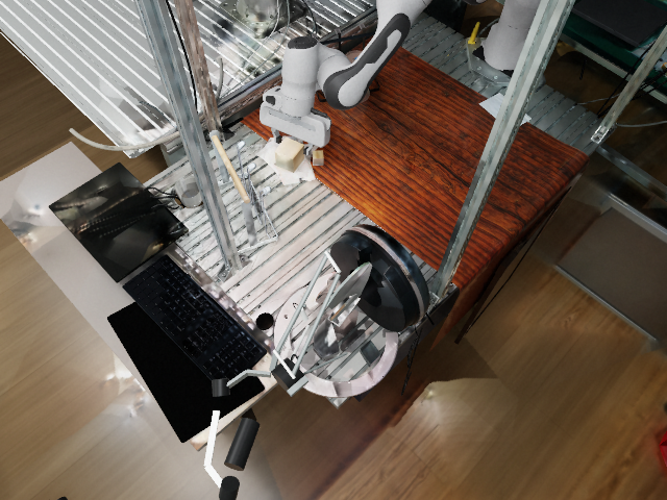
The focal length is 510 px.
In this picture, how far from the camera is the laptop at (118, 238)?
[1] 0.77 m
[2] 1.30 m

[2]

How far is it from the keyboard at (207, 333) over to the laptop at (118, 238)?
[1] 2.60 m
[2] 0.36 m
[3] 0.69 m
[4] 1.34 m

[2]

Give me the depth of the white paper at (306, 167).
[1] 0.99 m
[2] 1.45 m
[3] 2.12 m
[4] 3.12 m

[2]

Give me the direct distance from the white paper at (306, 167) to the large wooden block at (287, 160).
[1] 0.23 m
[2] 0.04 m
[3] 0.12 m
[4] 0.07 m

[4]

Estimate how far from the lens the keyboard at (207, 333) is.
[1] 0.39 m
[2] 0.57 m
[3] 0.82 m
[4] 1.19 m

[4]

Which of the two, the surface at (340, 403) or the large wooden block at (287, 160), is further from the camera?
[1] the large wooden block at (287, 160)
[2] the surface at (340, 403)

[1]

